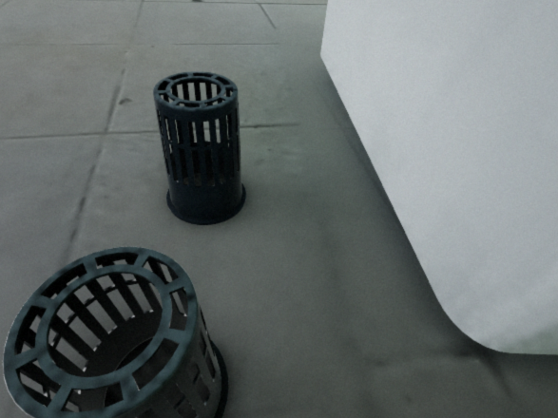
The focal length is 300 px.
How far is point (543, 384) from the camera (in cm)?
19.9
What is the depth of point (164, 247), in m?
0.26
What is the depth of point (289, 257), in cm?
25.5
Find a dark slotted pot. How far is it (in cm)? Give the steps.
Location: (188, 161)
Edges: (192, 71), (212, 224)
Span in the image = √((212 - 192)² + (224 - 71)²) = 154 px
Actual span ≈ 12.9 cm
Depth = focal length · actual span / span in the image = 300 · 12.9 / 154 = 25.1 cm
